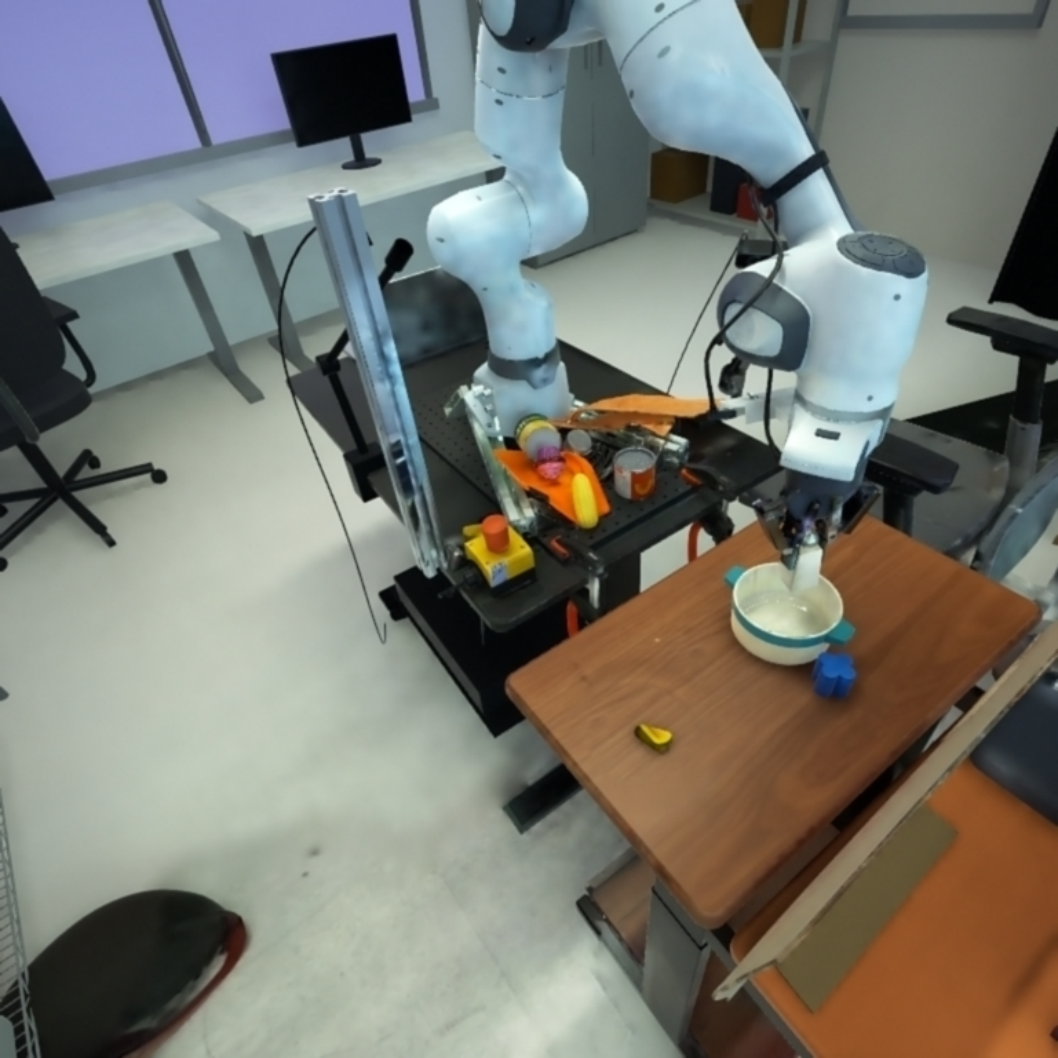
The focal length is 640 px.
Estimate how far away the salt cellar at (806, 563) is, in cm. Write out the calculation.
Real span ≈ 6.2 cm
Edges: (786, 585), (822, 548)
Span in pixels = √((822 - 786)² + (585 - 548)²) = 52 px
Distance from the camera = focal length × real span / span in pixels = 640 × 6.2 / 52 = 76.3 cm
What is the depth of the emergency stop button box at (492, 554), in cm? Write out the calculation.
Real span ≈ 9.0 cm
Edges: (482, 534), (509, 589)
Span in pixels = √((509 - 482)² + (589 - 534)²) = 61 px
Distance from the camera = focal length × real span / span in pixels = 640 × 9.0 / 61 = 94.4 cm
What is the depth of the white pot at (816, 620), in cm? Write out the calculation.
Real span ≈ 13.0 cm
Edges: (731, 620), (842, 603)
Span in pixels = √((842 - 731)² + (620 - 603)²) = 112 px
Distance from the camera = focal length × real span / span in pixels = 640 × 13.0 / 112 = 74.3 cm
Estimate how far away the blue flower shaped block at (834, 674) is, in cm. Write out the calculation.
Real span ≈ 4.7 cm
Edges: (812, 673), (855, 676)
Span in pixels = √((855 - 812)² + (676 - 673)²) = 43 px
Distance from the camera = focal length × real span / span in pixels = 640 × 4.7 / 43 = 70.0 cm
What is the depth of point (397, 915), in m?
1.301
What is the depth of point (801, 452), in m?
0.579
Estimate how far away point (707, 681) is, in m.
0.773
